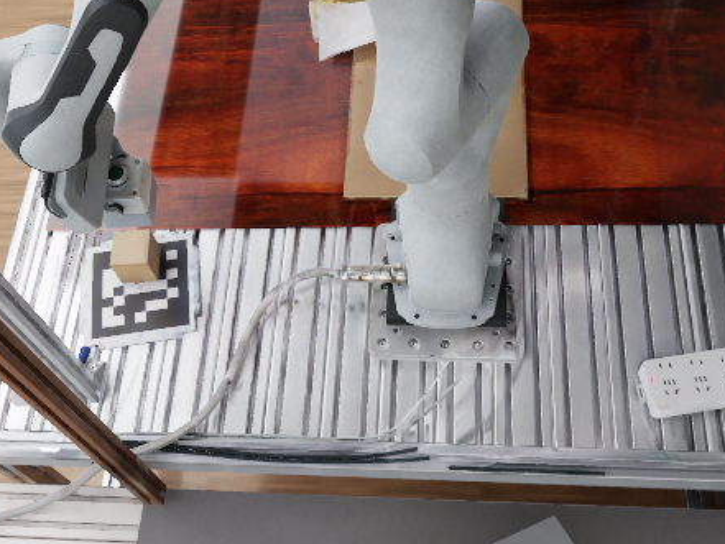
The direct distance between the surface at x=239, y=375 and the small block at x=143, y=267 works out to 0.2m.
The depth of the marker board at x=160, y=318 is 1.4m.
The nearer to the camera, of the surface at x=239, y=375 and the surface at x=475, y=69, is the surface at x=475, y=69.
